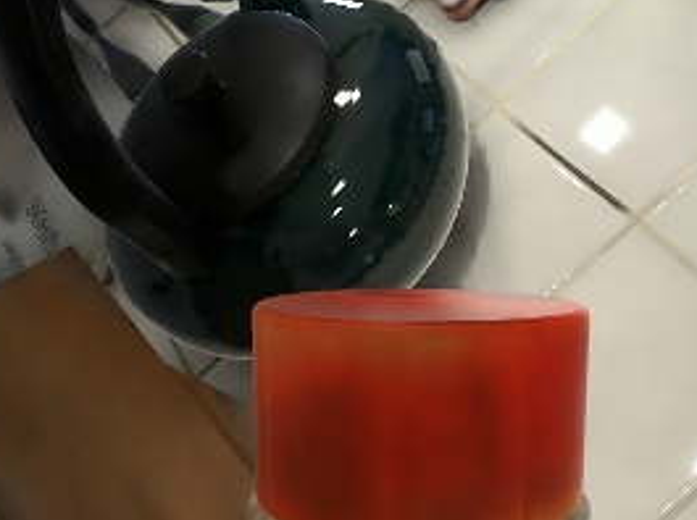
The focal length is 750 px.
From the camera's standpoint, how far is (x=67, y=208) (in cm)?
52.5

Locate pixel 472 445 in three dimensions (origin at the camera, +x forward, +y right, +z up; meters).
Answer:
(0.076, 0.013, -0.020)

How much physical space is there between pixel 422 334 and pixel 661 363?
271 millimetres

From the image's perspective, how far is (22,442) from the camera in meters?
0.217

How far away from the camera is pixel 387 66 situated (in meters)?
0.353

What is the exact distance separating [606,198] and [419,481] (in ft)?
1.026

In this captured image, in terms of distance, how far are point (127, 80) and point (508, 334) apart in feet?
1.681

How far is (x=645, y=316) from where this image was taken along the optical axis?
324 mm

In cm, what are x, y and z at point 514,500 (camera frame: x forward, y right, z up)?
(7.8, 1.8, -2.6)

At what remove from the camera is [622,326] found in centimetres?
32.7

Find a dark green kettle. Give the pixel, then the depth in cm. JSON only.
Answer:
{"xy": [169, 271], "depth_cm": 35.0}

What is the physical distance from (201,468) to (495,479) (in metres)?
0.233

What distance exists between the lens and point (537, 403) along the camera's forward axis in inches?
3.10

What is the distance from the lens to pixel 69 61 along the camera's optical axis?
0.965 ft

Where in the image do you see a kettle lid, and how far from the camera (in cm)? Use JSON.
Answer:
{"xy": [238, 127], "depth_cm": 34.9}

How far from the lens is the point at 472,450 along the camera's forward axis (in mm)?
76
